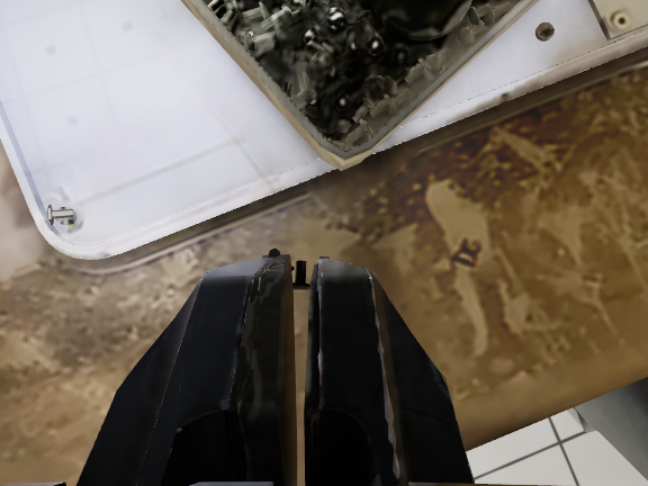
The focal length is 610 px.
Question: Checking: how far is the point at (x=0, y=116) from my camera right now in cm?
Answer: 14.3 cm.

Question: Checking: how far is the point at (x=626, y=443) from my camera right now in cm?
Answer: 28.8 cm.

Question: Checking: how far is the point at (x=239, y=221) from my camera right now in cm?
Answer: 15.3 cm.

